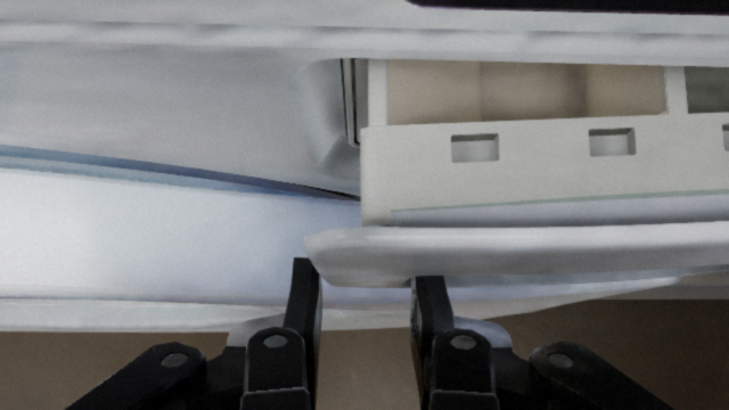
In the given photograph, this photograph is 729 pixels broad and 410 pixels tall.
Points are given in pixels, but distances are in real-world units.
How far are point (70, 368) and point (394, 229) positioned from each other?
37.57 inches

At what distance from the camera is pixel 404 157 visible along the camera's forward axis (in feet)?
0.47

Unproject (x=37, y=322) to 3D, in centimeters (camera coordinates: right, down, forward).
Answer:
(-26.5, 9.5, 61.1)

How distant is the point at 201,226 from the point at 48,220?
43 mm

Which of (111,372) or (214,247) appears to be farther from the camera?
(111,372)

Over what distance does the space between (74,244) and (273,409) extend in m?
0.11

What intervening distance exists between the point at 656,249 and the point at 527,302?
16.2cm

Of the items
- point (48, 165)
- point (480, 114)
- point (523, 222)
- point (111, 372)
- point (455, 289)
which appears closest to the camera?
point (523, 222)

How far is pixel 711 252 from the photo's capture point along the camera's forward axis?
0.15m

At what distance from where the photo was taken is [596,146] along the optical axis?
0.500 feet

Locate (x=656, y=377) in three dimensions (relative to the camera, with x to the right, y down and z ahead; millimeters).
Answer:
(380, 224, 981)

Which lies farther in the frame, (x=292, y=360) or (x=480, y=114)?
(x=480, y=114)

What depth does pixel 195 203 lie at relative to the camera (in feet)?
0.75

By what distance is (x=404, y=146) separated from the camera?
14.5 cm

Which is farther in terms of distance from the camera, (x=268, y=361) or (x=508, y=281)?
(x=508, y=281)

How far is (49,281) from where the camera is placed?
0.694 ft

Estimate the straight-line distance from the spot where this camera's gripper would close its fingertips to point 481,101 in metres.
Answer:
0.06

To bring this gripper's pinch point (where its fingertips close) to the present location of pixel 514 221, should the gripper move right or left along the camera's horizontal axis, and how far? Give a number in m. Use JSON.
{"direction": "right", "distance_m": 0.028}

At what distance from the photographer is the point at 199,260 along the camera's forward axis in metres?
0.23

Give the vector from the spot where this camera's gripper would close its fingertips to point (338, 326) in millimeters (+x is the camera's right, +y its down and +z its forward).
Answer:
(-19, 67, 359)

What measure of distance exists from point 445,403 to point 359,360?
87.1 centimetres

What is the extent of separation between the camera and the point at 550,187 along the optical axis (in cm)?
14.5

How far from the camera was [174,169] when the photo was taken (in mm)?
262

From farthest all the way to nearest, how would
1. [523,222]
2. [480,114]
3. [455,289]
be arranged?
[455,289]
[480,114]
[523,222]

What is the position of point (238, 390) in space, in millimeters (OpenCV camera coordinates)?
(-24, 36, 146)

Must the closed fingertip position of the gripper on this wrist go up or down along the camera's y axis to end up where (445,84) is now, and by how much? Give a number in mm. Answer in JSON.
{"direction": "up", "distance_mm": 51}

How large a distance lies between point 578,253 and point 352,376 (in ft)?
2.85
